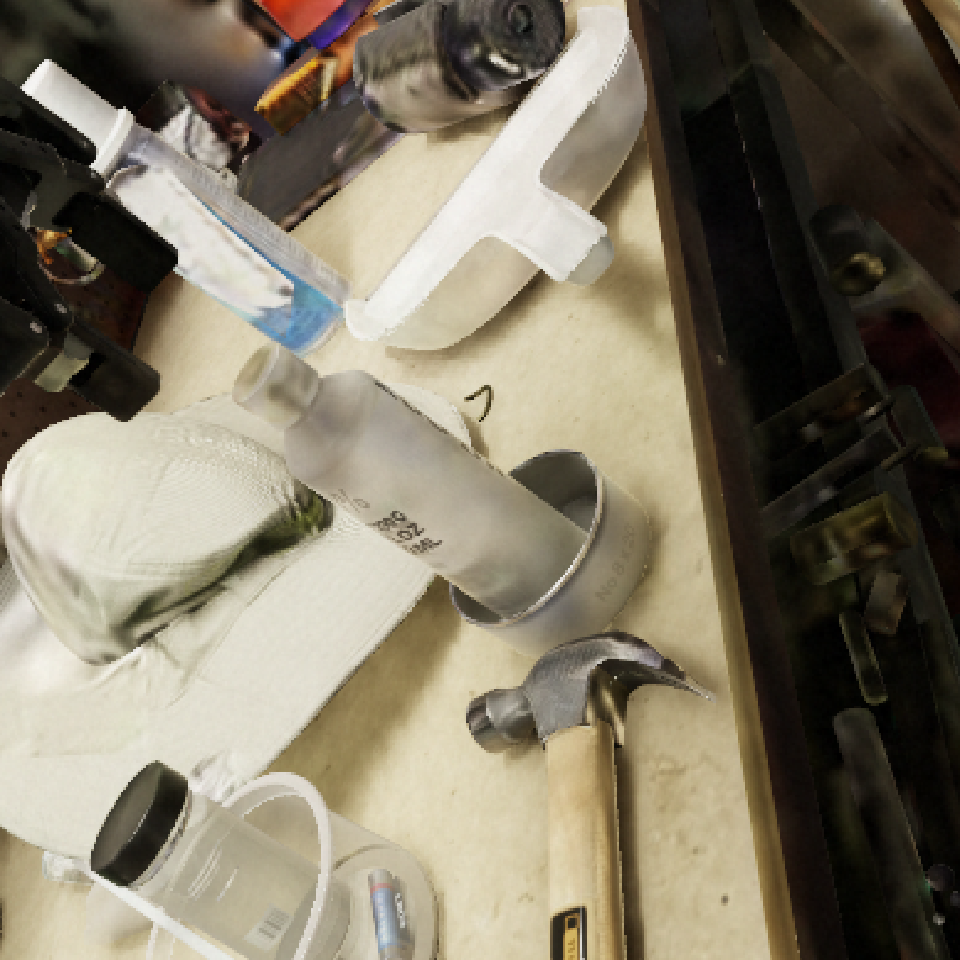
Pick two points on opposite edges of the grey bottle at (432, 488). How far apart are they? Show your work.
Actual size: about 4.9 cm
Edges: (393, 542), (465, 444)
Apparent size = sqrt((465 - 393)^2 + (542 - 444)^2) = 122 px
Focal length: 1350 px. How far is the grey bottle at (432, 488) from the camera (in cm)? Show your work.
Depth = focal length * actual size / apparent size = 1350 * 4.9 / 122 = 54.2 cm
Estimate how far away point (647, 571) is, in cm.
55.1
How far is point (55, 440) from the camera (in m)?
0.767
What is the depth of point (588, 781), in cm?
48.4
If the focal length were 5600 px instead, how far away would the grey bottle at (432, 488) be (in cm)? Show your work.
Depth = focal length * actual size / apparent size = 5600 * 4.9 / 122 = 224.9 cm
